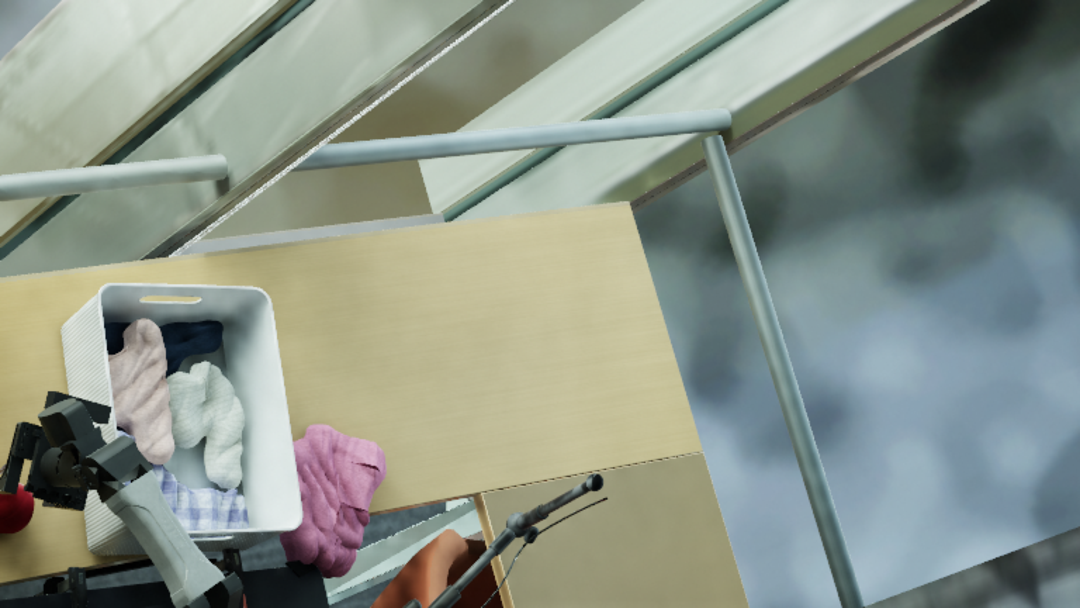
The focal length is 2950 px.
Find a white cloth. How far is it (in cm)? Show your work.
Position in the image: (220, 414)
Edges: (201, 361), (214, 482)
Apparent size = √((214 − 201)² + (482 − 361)²) = 122 px
Real size ≈ 18.5 cm
Distance from the camera = focal length × real size / apparent size = 2950 × 18.5 / 122 = 447.3 cm
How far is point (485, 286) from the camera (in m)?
4.90
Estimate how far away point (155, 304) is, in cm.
444.0
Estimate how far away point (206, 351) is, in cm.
452.7
